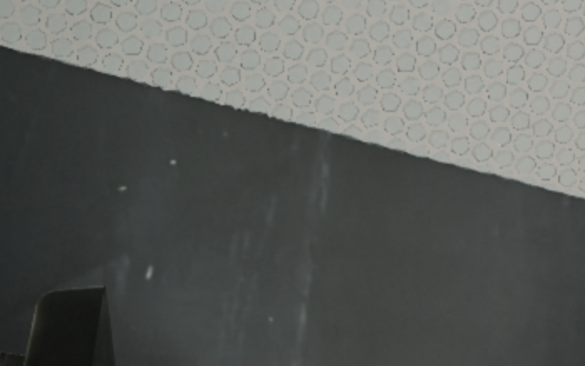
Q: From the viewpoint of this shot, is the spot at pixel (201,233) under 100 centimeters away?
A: Yes
